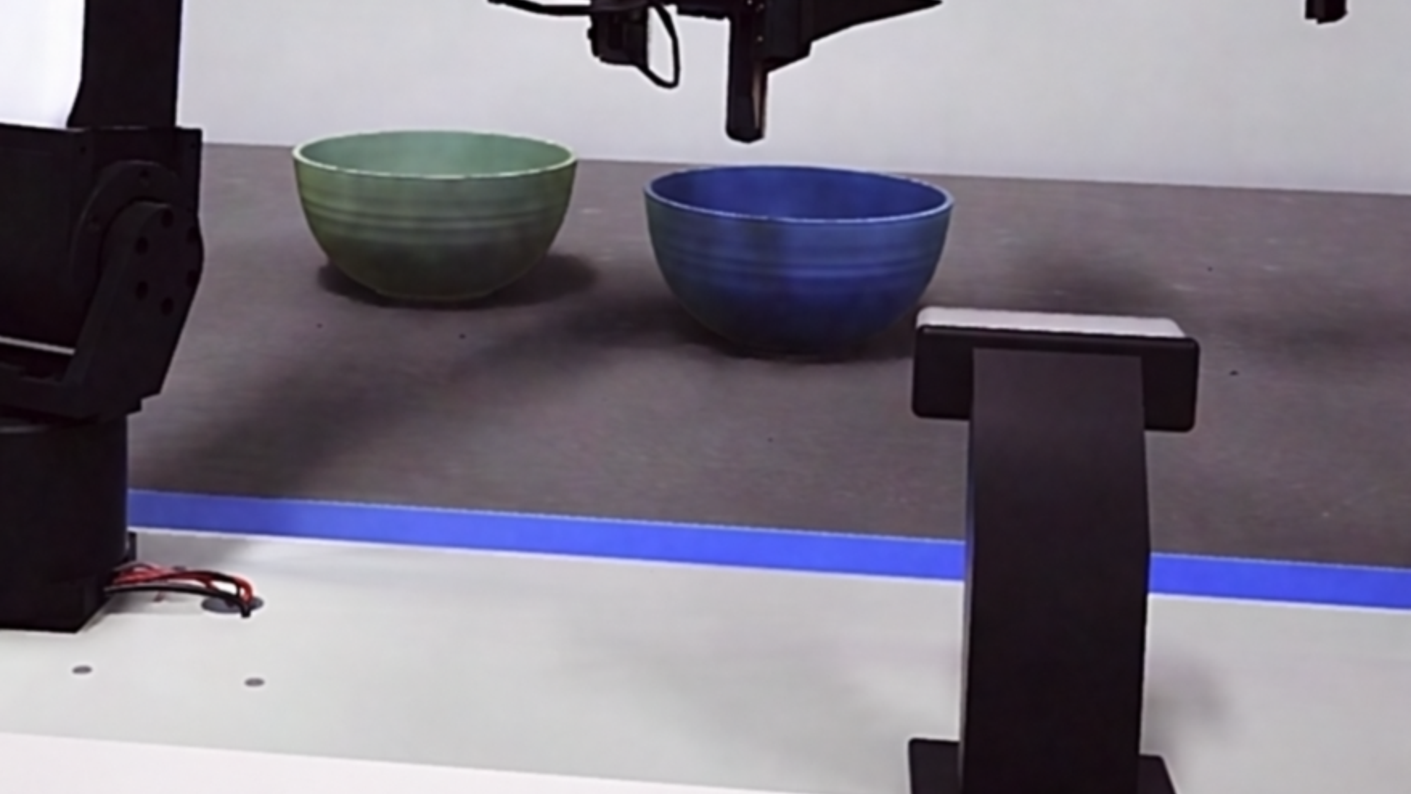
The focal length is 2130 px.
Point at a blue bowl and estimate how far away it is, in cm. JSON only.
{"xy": [786, 256], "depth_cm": 95.1}
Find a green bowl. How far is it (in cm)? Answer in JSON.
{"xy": [394, 214], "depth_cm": 103.8}
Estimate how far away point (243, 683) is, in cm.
59.7
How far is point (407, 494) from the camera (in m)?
0.786
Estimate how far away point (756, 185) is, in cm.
108.6
